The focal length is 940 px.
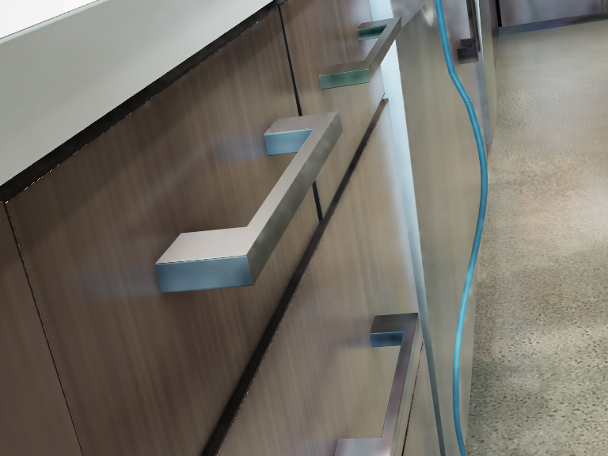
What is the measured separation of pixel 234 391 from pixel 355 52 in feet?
1.530

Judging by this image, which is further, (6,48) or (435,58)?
(435,58)

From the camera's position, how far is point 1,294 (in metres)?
0.285

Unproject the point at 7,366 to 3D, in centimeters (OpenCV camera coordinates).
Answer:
(-9.0, 4.2, 28.4)

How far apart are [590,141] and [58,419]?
270.6 centimetres

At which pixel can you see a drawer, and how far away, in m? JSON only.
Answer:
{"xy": [423, 431], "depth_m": 1.037}

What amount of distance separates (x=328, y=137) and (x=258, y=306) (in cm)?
10.9

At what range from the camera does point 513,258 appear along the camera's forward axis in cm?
214.3

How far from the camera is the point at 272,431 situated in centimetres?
51.4

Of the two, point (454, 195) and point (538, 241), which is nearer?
point (454, 195)

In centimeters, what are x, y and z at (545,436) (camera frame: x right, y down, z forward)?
(38.3, 33.1, 149.1)

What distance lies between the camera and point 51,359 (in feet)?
1.015

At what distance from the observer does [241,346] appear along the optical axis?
1.614ft

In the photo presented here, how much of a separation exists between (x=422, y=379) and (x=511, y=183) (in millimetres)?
1635

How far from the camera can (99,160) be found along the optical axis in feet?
1.169

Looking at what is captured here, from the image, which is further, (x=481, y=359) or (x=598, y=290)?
(x=598, y=290)

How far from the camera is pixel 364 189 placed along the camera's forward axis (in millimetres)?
833

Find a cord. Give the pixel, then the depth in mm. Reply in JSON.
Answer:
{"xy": [456, 365], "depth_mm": 1143}

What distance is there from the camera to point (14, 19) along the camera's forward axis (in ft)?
1.068
